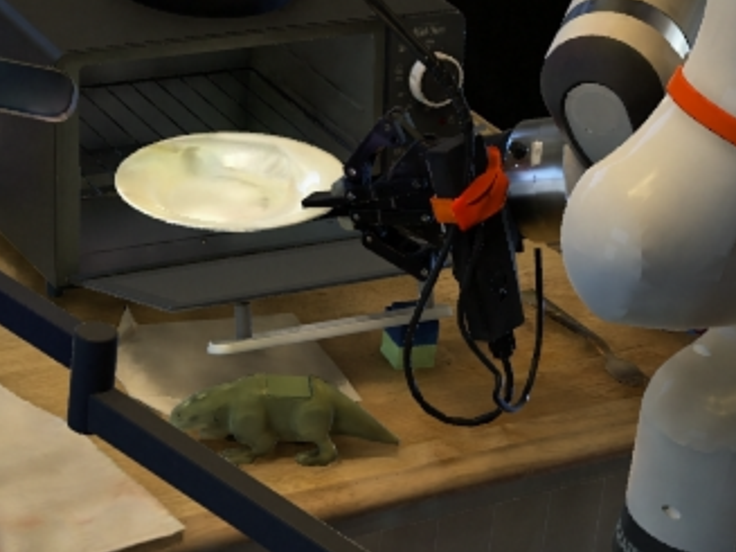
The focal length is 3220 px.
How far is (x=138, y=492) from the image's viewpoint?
87.78 inches

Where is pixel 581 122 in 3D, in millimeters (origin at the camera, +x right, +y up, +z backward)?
(143, 102, -2153)

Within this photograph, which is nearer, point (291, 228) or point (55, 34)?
point (55, 34)

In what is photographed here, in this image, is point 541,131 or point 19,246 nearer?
point 541,131

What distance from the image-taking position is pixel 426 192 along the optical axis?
230.1 cm

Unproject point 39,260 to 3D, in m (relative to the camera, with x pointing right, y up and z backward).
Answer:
(-0.251, 0.012, -2.468)

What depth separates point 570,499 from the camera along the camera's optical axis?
96.13 inches

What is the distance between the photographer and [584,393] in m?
2.44

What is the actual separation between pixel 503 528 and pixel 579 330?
18.8 cm

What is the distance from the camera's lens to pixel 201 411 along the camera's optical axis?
7.466 feet

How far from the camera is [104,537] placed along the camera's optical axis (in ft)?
7.13

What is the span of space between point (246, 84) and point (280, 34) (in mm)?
244

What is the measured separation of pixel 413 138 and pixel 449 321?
265mm

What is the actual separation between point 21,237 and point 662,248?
2.573ft

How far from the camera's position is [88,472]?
224.9 centimetres

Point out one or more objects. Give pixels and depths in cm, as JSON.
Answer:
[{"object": "green dinosaur toy", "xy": [248, 406], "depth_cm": 227.2}, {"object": "white plate", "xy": [284, 170], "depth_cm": 243.0}]

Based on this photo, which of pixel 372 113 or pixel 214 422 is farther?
pixel 372 113

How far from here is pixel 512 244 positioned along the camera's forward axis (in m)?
2.24
